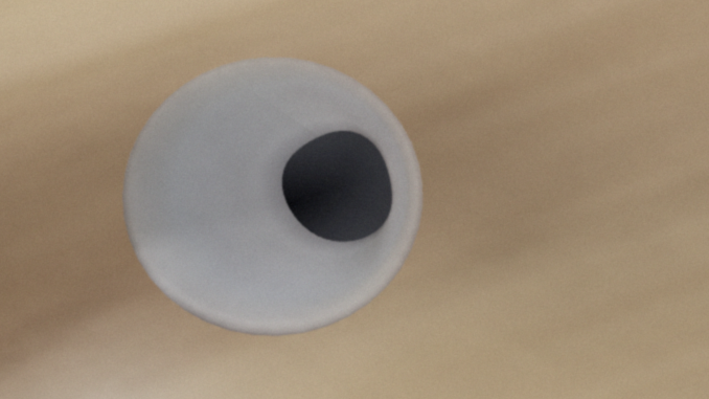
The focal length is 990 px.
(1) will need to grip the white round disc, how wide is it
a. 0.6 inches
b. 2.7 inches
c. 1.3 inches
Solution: b.
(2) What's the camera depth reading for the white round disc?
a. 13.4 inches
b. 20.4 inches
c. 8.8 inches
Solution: c.
